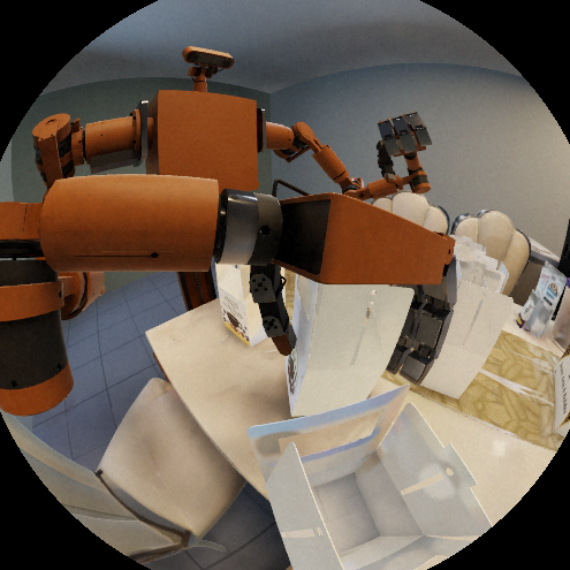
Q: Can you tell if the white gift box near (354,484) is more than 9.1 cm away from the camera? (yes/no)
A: Yes
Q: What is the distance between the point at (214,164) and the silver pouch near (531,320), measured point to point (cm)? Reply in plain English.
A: Around 104.4 cm, point to point.
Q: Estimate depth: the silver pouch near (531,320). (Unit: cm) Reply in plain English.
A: Its depth is about 34.7 cm.
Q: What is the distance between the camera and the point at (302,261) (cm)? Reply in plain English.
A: Close to 9.2 cm.
